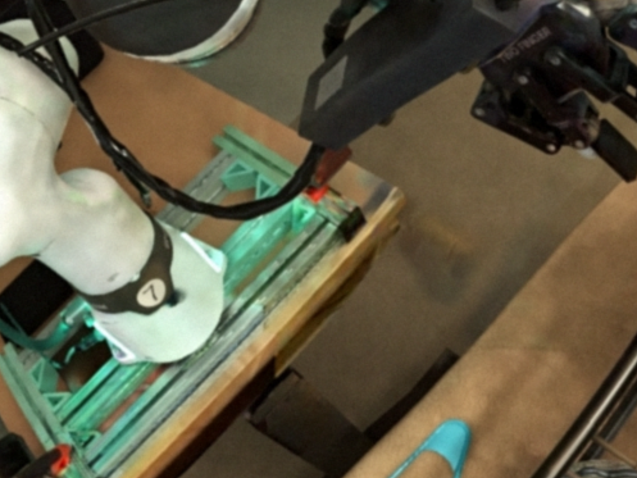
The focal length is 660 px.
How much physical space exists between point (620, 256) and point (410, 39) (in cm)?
56.7

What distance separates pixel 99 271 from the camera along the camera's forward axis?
62.1 cm

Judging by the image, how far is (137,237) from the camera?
25.32 inches

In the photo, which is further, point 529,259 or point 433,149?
point 433,149

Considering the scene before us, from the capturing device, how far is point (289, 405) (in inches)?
36.63

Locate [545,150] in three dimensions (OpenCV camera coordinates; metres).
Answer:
(0.134, -0.050, 0.371)

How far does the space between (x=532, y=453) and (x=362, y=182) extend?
1.372 ft

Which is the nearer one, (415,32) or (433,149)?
(415,32)

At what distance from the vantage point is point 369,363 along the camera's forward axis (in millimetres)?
1553

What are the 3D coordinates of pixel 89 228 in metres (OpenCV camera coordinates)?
(-0.210, -0.007, 0.579)

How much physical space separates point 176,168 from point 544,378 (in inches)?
24.85

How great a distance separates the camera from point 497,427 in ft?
2.10

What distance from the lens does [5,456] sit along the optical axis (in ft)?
2.58

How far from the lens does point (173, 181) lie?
0.99 metres

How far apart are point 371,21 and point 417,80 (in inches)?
1.58

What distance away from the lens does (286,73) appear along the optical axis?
2.22 metres

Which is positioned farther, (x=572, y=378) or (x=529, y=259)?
(x=529, y=259)
